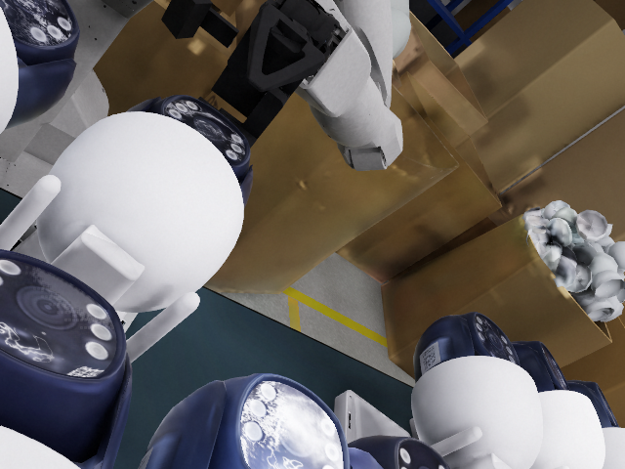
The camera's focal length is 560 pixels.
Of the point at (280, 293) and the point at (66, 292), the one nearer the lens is the point at (66, 292).
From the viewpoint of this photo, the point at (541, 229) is 217.4 cm away.
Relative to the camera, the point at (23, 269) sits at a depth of 22.4 cm.
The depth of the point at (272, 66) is 52.5 cm.
